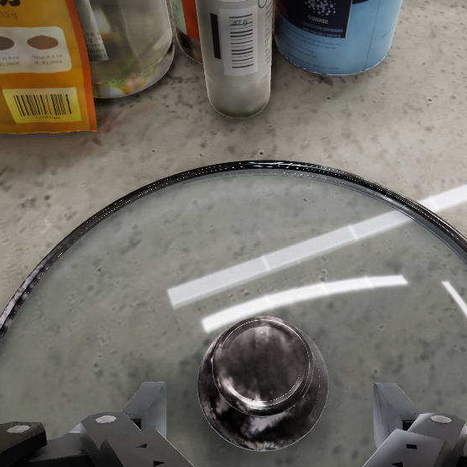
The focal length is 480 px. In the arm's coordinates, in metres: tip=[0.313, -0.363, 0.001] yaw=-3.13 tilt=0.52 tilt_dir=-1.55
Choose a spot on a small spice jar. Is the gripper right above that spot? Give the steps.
Small spice jar: at (234, 52)
Going straight down, the gripper lands at: (269, 409)
Error right in the image ≈ -0.018 m
Error up in the image ≈ 0.184 m
Image right, in the arm's axes = (cos(yaw), sin(yaw)) = (cos(-3.13), sin(-3.13)) = (-1.000, -0.012)
Image up, in the arm's axes = (-sin(yaw), cos(yaw)) = (0.012, -1.000)
Move = error right × image right + error up × image up = -0.018 × (-1.000, -0.012) + 0.184 × (0.012, -1.000) = (0.020, -0.184) m
New position = tip + move = (0.313, -0.363) + (0.020, -0.184) = (0.333, -0.547) m
Distance to move = √(0.020² + (-0.184)²) = 0.185 m
Lined up (within 0.02 m)? 0.185 ≥ 0.02, so no
